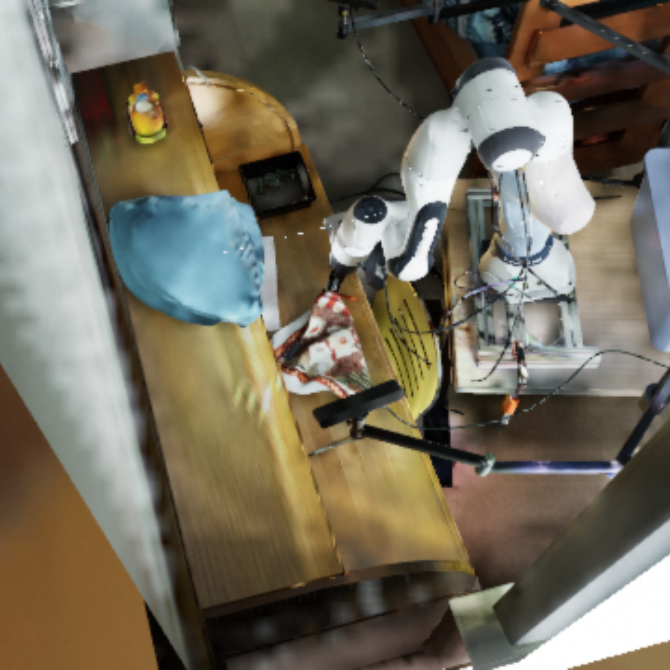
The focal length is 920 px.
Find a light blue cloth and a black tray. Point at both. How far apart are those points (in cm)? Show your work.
Light blue cloth: at (174, 237), depth: about 177.2 cm
Black tray: at (293, 203), depth: about 236.2 cm
Gap across the image: about 32.4 cm
Depth gap = 236.2 - 177.2 = 59.0 cm
Total distance = sqrt(gap across the image^2 + depth gap^2) = sqrt(32.4^2 + 59.0^2) = 67.3 cm
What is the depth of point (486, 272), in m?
2.186
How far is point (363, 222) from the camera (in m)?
1.928
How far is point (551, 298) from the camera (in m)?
2.176
